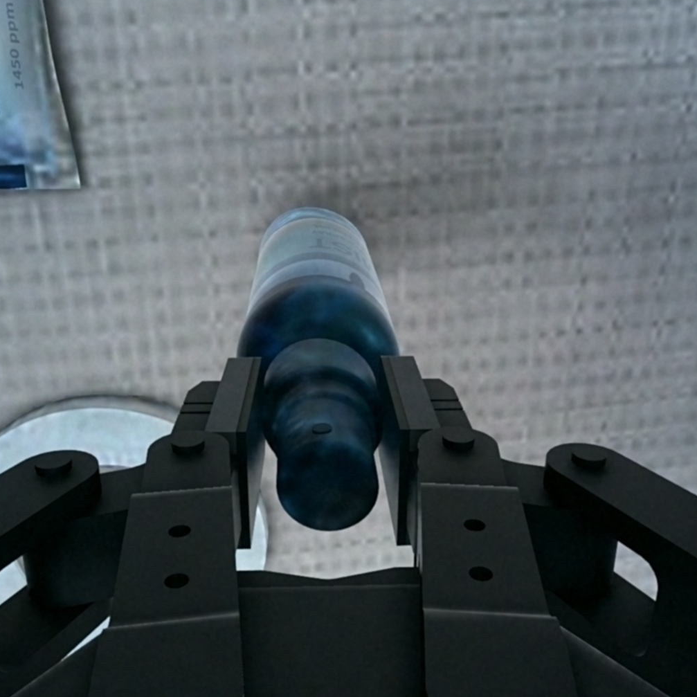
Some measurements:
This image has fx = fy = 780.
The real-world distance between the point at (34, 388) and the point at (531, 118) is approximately 8.8 in.
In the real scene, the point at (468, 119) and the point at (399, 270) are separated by 2.5 in, point to point.
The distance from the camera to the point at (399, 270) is 12.2 in.
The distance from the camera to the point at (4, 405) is 12.6 in.
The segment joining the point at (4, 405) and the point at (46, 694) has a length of 10.8 in.
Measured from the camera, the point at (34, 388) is 12.5 in away.
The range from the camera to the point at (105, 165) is 11.4 in.
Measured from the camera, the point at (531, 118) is 11.4 in away.
